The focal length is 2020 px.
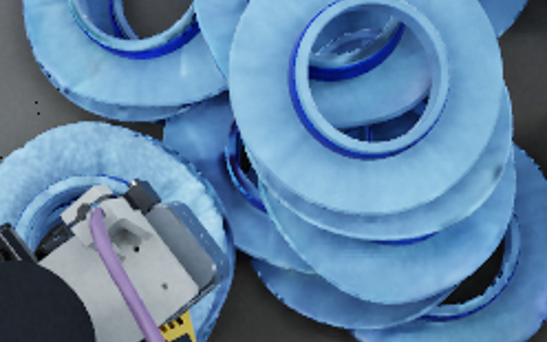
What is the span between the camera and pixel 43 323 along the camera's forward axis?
0.772 meters

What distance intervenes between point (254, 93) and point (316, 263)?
0.098m

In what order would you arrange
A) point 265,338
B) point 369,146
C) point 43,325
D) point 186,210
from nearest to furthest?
point 43,325 → point 186,210 → point 369,146 → point 265,338

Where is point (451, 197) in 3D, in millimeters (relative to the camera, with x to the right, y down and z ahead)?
(87, 13, 991)

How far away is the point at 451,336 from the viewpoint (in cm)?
106.9

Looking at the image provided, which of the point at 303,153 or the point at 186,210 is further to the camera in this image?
the point at 303,153

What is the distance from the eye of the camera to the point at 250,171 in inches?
42.38

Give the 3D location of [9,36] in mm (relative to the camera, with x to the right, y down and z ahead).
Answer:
(-142, -72, 1082)

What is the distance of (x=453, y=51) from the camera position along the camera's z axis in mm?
983

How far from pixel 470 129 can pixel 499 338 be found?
5.55 inches

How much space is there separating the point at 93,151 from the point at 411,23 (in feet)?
0.581

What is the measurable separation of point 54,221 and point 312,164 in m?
0.156

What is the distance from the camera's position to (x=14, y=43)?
3.550 ft

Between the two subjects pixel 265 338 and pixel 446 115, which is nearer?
pixel 446 115

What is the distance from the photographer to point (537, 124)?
109.8 centimetres

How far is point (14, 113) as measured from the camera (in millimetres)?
1076

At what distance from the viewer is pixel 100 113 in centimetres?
105.8
